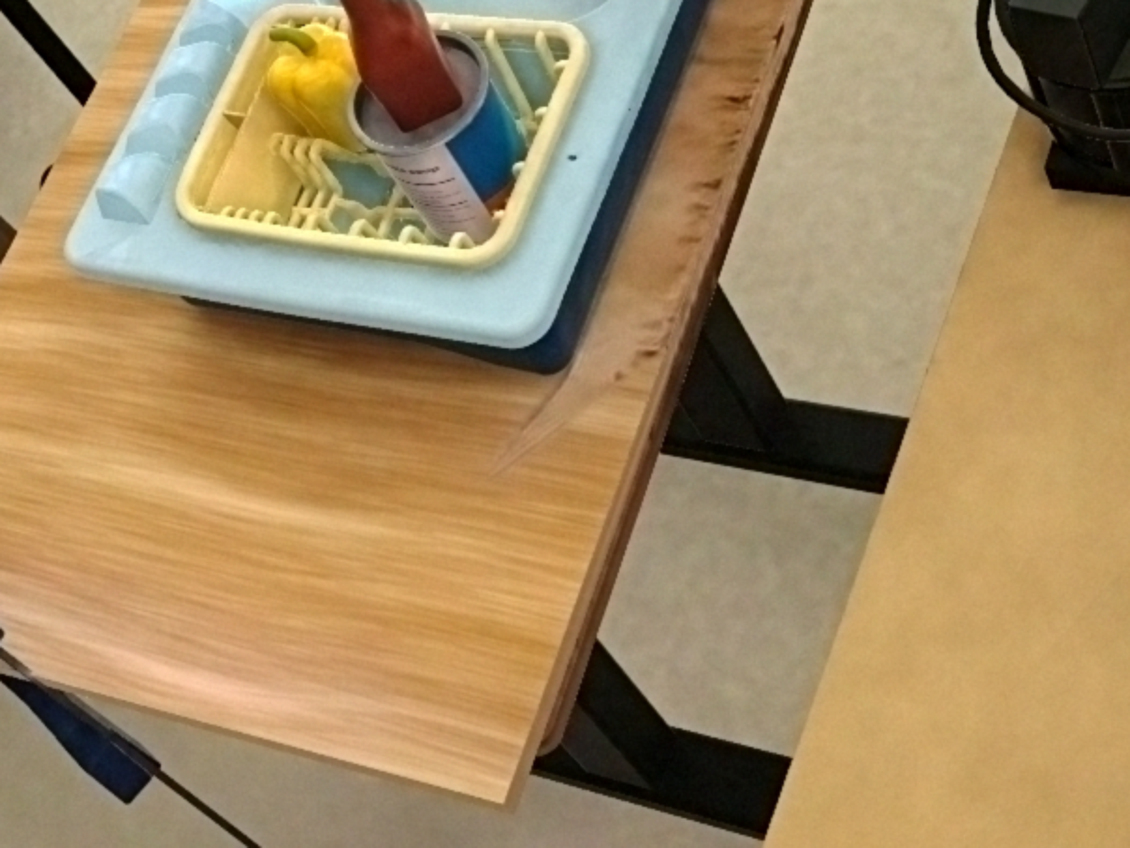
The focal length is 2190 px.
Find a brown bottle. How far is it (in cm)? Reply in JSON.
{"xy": [406, 58], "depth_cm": 91.8}
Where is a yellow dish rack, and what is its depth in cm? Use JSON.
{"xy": [251, 143], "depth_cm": 103.9}
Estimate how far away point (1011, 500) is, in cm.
89.4
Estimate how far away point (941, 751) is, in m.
0.85
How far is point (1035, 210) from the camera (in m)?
0.97
